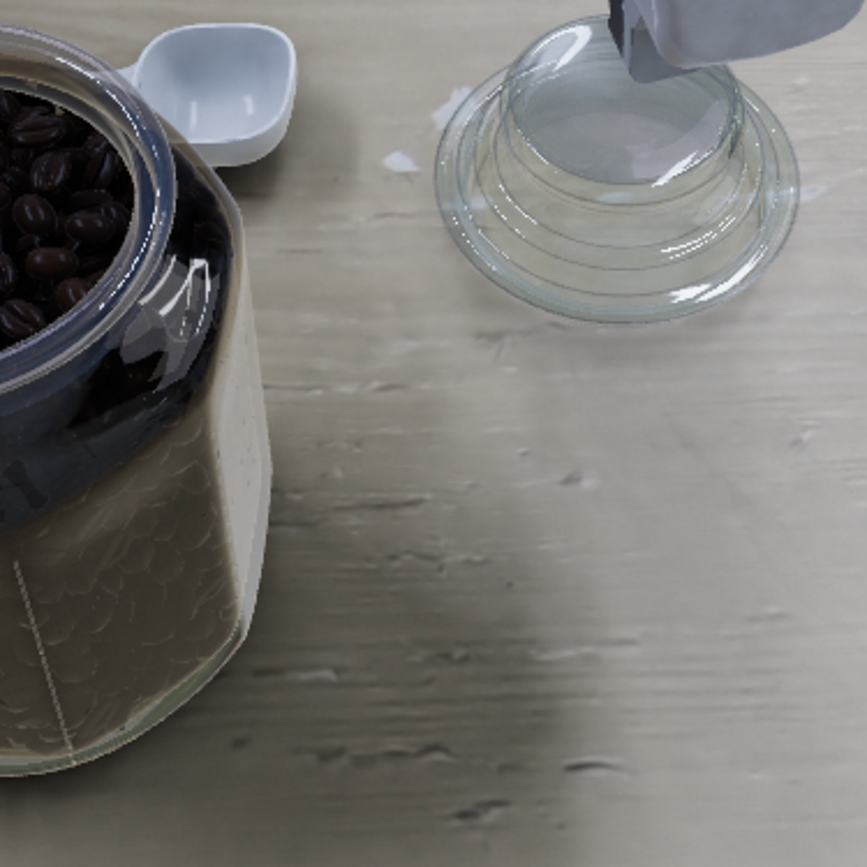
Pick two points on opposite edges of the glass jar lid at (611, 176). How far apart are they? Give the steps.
Real span ≈ 8.2 cm
Opposite edges: (506, 66), (728, 300)
Span in the image = sqrt((728 - 506)^2 + (300 - 66)^2) = 323 px
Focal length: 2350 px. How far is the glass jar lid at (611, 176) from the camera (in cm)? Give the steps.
Depth = focal length * real span / span in the image = 2350 * 8.2 / 323 = 59.7 cm
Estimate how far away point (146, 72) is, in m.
0.637
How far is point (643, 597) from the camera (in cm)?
55.6
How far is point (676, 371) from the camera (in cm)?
59.9
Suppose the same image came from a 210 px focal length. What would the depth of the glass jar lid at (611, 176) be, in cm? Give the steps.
Depth = focal length * real span / span in the image = 210 * 8.2 / 323 = 5.3 cm
